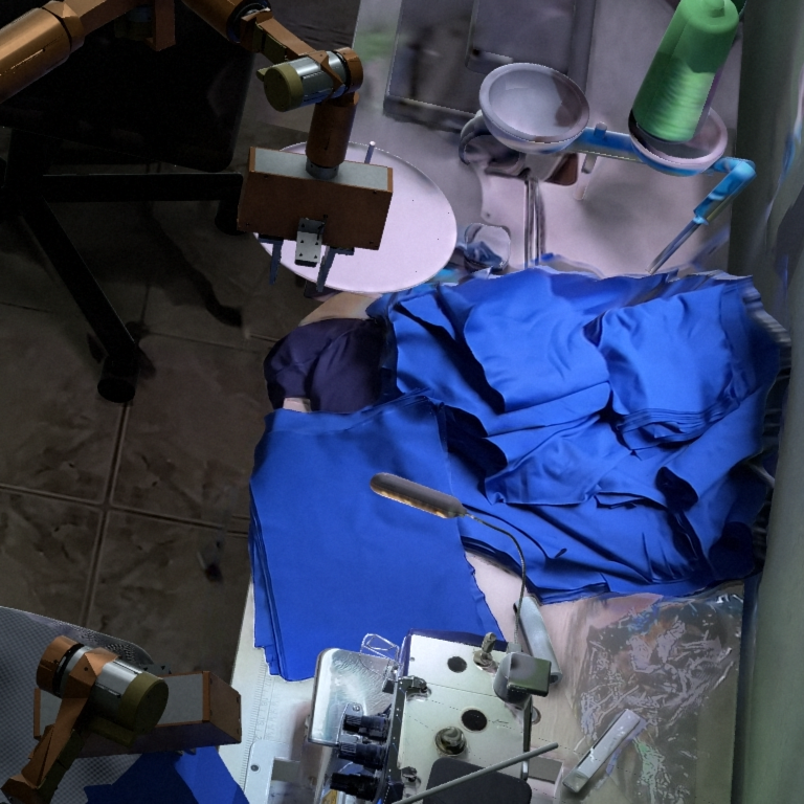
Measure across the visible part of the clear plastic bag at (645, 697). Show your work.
Real span ≈ 15.3 cm
Endpoints: (561, 682), (699, 707)
Span in pixels = √((699 − 561)² + (707 − 682)²) = 140 px
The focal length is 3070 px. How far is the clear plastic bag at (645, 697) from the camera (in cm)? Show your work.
Depth = focal length × real span ÷ span in pixels = 3070 × 15.3 ÷ 140 = 335.5 cm
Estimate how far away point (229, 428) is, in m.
4.479
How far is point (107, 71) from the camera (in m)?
4.233
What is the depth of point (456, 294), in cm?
352.5
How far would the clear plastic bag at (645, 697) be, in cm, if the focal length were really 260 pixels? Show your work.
Depth = focal length × real span ÷ span in pixels = 260 × 15.3 ÷ 140 = 28.4 cm
